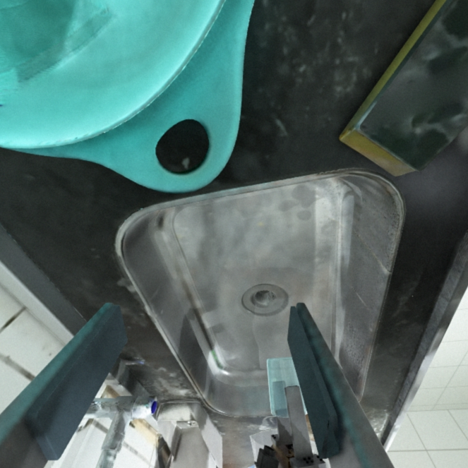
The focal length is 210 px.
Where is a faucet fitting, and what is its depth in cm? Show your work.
Position in the image: (142, 411)
Endpoints: (132, 407), (156, 407)
Size in the image = 156 - 132 = 24 px
Actual size ≈ 3.4 cm
Distance from the camera = focal length · actual size / size in the image = 210 · 3.4 / 24 = 29.8 cm
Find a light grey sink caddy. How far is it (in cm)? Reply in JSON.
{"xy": [210, 432], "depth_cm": 48.9}
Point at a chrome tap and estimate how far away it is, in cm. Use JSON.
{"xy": [123, 409], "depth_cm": 30.6}
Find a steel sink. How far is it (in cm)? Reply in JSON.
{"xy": [147, 284], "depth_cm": 30.3}
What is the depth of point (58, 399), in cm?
6.3
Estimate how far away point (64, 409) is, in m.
0.065
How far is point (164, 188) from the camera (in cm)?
11.3
